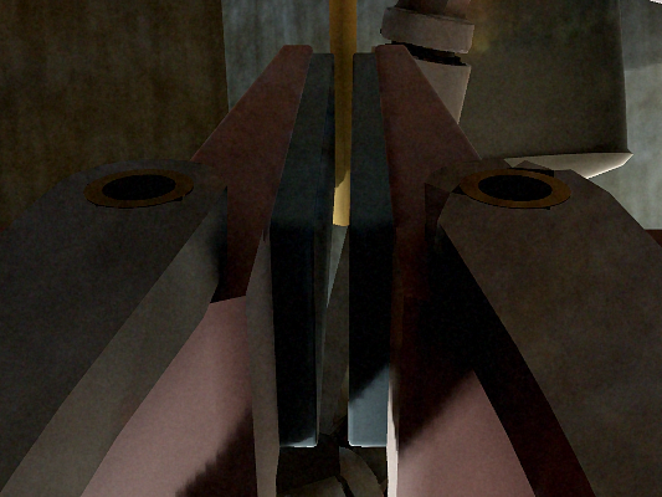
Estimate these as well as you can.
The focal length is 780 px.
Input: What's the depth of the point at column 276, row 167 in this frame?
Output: 6.2 centimetres
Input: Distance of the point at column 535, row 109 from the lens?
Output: 113.7 centimetres
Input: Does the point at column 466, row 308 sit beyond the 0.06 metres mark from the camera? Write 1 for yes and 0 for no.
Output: 0
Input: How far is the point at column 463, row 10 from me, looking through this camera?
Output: 49.6 centimetres
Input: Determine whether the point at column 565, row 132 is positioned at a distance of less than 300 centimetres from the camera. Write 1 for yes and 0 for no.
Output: 1
